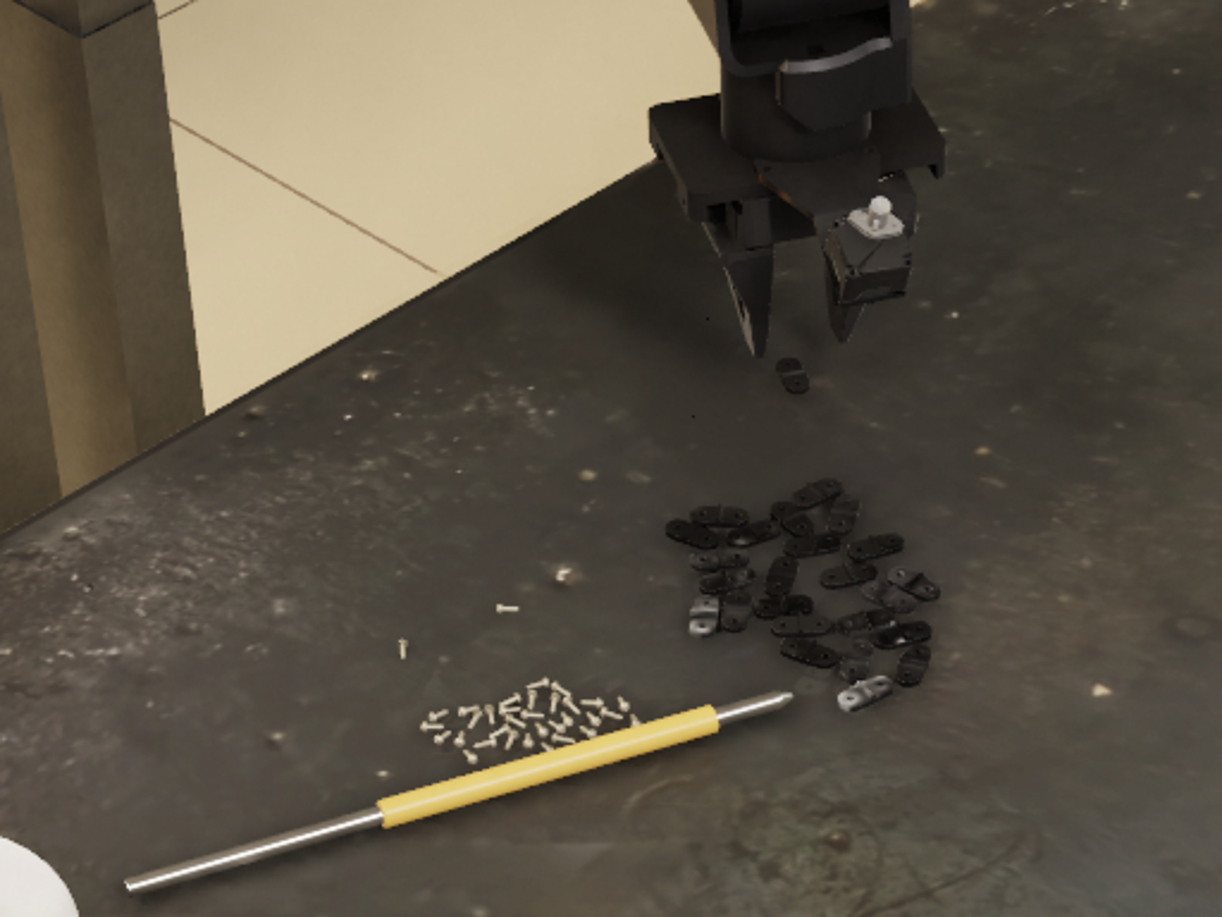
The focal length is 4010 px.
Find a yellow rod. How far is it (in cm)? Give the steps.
Position in the image: (600, 748)
Edge pixels: (124, 889), (792, 695)
Size in the image = √((792 - 124)² + (889 - 695)²) = 696 px
Physical size ≈ 24.9 cm
Distance from the camera = focal length · physical size / size in the image = 4010 · 24.9 / 696 = 143.5 cm
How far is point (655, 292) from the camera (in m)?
1.65
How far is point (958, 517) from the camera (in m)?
1.53
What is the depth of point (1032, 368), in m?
1.60
